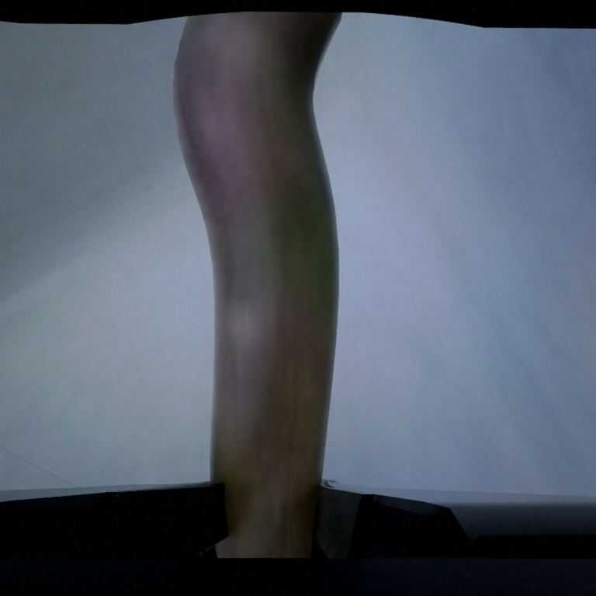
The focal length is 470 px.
Distance of the spot at 74,350 from camera < 5 inches? Reply YES or NO.

NO.

What distance is the spot at 132,251 from the camera at? In inches, please. Roughly is fine. Number only.

10

please estimate depth for the spot at 167,83
In inches, please. Roughly is fine. Number only.

7

How far off is the spot at 410,201 from whoever took this picture? In inches, please. Roughly is fine. Number only.

9

What's the distance to the spot at 513,63 from the camera position? In inches, please. Roughly is fine. Number only.

4

In terms of distance from the camera, does the spot at 73,321 exceed the spot at 60,50? Reply YES or NO.

YES.

